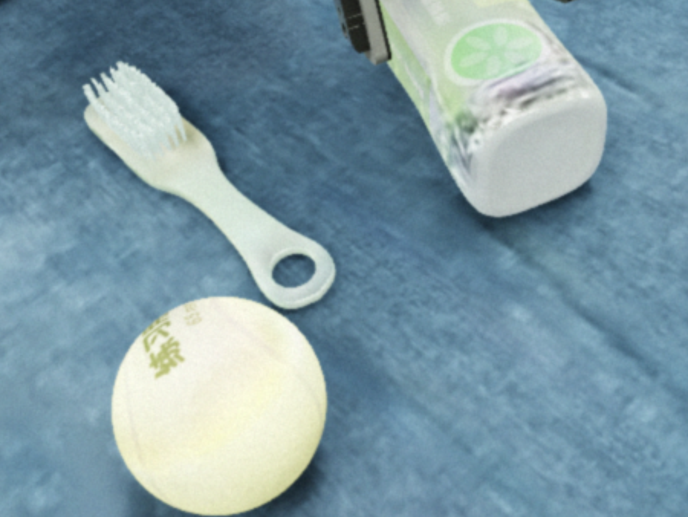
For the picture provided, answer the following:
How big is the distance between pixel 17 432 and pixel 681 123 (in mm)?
288

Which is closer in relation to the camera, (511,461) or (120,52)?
(511,461)

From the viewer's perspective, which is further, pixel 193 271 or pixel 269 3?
pixel 269 3

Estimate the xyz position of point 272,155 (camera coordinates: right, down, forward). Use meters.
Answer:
(-0.032, -0.046, 0.359)

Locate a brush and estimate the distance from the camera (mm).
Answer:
(133, 136), 347 mm

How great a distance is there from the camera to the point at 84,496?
280 mm

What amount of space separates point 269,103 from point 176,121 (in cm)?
4.7

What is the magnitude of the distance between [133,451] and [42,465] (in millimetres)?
73

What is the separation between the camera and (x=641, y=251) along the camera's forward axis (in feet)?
1.01

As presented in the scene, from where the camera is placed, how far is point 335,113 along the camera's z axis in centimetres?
36.9

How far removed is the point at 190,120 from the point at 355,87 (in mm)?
79

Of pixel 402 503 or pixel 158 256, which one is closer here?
pixel 402 503

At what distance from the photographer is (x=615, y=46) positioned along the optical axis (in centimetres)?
37.2

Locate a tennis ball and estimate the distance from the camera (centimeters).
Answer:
[185, 406], 22.5 centimeters

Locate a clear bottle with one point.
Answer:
[502, 92]

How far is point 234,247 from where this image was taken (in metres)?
0.33

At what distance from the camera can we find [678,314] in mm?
291

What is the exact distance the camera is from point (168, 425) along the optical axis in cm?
22.5

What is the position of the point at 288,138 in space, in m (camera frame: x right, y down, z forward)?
(-0.025, -0.054, 0.364)

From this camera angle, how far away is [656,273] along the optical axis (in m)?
0.30
